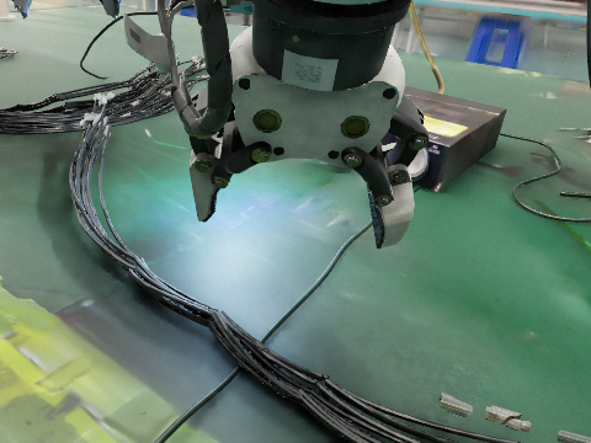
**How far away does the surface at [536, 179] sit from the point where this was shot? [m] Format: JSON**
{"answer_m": 0.593}

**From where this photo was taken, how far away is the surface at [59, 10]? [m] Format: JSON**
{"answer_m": 1.599}

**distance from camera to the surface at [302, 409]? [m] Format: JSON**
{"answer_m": 0.283}

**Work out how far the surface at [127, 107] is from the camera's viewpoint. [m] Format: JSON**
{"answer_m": 0.727}

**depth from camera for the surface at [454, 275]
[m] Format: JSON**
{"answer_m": 0.419}

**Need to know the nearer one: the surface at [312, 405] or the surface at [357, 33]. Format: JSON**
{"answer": "surface at [357, 33]"}

